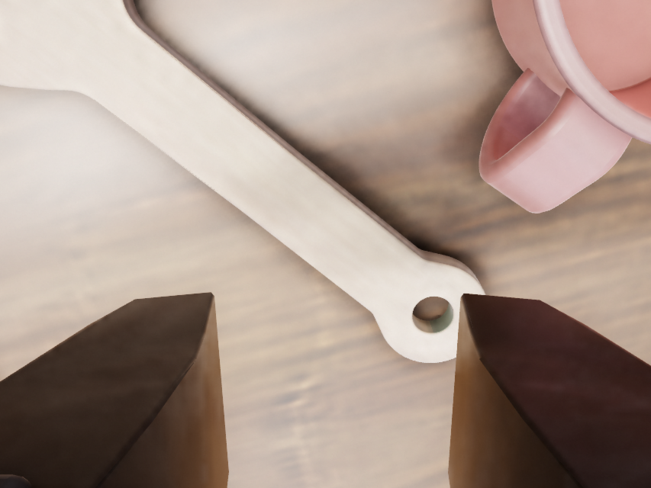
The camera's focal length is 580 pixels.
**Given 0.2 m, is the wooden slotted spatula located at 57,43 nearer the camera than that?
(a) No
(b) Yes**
b

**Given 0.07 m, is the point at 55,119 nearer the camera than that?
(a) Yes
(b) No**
b

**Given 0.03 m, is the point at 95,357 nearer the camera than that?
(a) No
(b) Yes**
a

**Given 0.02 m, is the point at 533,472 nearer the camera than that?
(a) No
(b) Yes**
a

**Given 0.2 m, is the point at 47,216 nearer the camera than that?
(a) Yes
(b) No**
a

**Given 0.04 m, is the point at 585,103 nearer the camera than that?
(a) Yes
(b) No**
b

